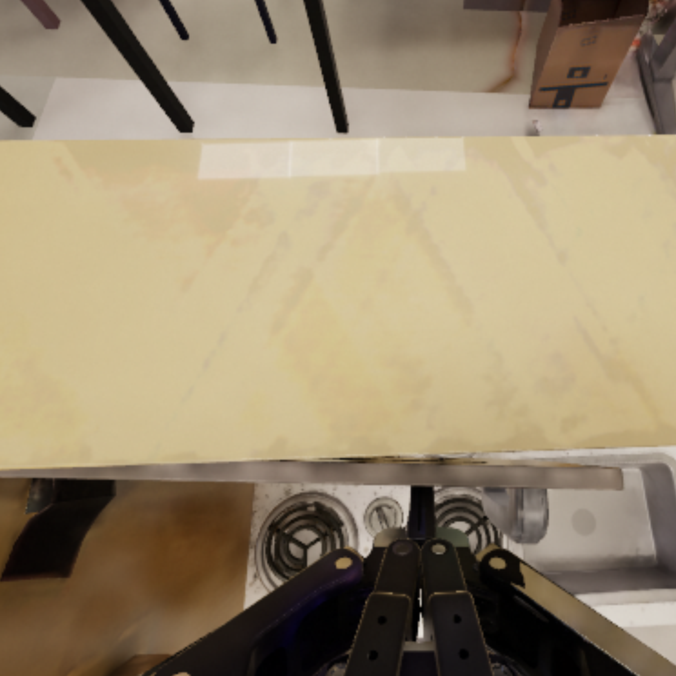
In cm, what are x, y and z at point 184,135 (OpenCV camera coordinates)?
(-50.0, -73.5, 155.1)

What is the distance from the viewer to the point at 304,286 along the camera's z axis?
0.584ft

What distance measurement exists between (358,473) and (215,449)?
0.06 metres

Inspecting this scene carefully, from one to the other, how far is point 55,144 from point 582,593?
0.66 m

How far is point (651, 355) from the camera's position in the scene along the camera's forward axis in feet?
0.45

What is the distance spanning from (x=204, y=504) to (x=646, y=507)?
24.16 inches

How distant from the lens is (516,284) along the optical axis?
0.16 metres

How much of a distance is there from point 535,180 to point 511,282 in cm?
5.6

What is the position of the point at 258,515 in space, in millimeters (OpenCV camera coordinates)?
(-90, 238, 569)

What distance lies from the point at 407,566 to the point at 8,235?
8.79 inches

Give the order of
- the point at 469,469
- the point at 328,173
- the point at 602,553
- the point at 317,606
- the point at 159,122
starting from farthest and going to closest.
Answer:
the point at 159,122 > the point at 602,553 > the point at 328,173 > the point at 469,469 > the point at 317,606

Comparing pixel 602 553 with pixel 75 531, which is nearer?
pixel 75 531

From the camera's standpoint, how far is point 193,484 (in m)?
0.44

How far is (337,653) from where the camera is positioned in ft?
0.40

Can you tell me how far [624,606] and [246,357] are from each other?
0.59 m

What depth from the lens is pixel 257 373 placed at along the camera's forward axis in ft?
0.56

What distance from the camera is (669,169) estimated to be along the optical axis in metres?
0.15

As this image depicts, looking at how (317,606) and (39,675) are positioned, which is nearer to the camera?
(317,606)

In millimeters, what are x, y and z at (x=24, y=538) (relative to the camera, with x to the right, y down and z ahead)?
(-167, 113, 272)

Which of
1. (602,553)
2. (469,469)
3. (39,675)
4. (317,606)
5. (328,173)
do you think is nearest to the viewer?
(317,606)

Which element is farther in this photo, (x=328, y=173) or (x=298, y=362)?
(x=328, y=173)

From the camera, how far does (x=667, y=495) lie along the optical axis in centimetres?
45.9

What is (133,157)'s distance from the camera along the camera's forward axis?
0.22 m
